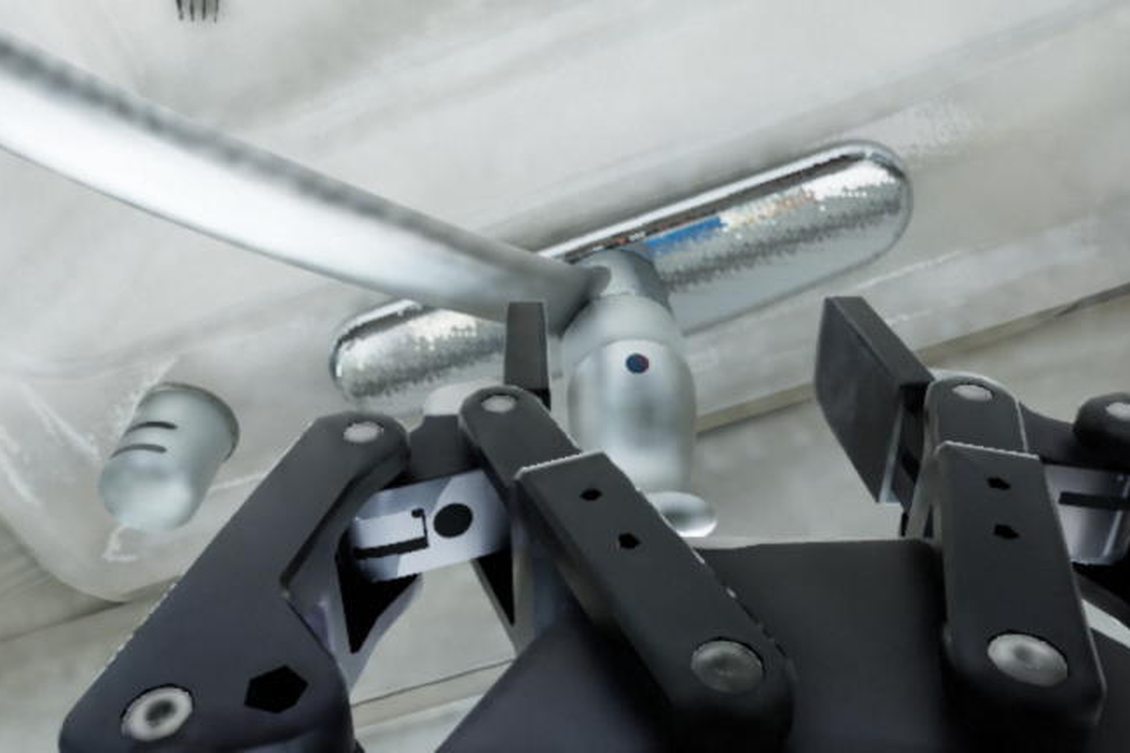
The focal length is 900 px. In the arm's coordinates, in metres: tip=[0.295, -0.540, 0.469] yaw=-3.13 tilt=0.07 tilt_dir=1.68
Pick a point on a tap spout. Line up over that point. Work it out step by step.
Tap spout: pixel (276, 204)
Going straight down, the gripper lands at: (569, 16)
Offset right in the picture ≈ -0.092 m
Offset up in the picture ≈ 0.004 m
Picture right, in the arm's axes = (cos(yaw), sin(yaw)) = (cos(-3.13), sin(-3.13)) = (-1.000, -0.012)
Picture up, in the arm's axes = (-sin(yaw), cos(yaw)) = (0.012, -1.000)
Move = offset right × picture right + offset up × picture up = -0.092 × (-1.000, -0.012) + 0.004 × (0.012, -1.000) = (0.092, -0.003) m
New position = tip + move = (0.295, -0.540) + (0.092, -0.003) = (0.387, -0.543) m
Length of the move = √(0.092² + (-0.003)²) = 0.092 m
Lined up before the move (within 0.02 m)? 0.092 ≥ 0.02, so no
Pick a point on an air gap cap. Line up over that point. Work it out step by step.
Air gap cap: pixel (175, 462)
Going straight down, the gripper lands at: (569, 16)
Offset right in the picture ≈ -0.172 m
Offset up in the picture ≈ -0.130 m
Picture right, in the arm's axes = (cos(yaw), sin(yaw)) = (cos(-3.13), sin(-3.13)) = (-1.000, -0.012)
Picture up, in the arm's axes = (-sin(yaw), cos(yaw)) = (0.012, -1.000)
Move = offset right × picture right + offset up × picture up = -0.172 × (-1.000, -0.012) + (-0.130) × (0.012, -1.000) = (0.170, 0.132) m
New position = tip + move = (0.295, -0.540) + (0.170, 0.132) = (0.465, -0.408) m
Length of the move = √(0.170² + 0.132²) = 0.215 m
Lined up before the move (within 0.02 m)? 0.215 ≥ 0.02, so no
